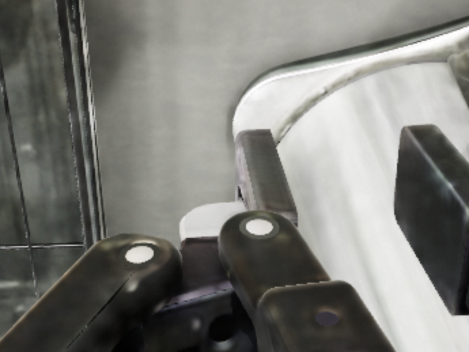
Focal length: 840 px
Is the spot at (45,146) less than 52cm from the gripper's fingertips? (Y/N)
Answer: Y.
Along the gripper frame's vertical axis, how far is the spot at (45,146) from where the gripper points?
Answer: Down by 9.5cm.
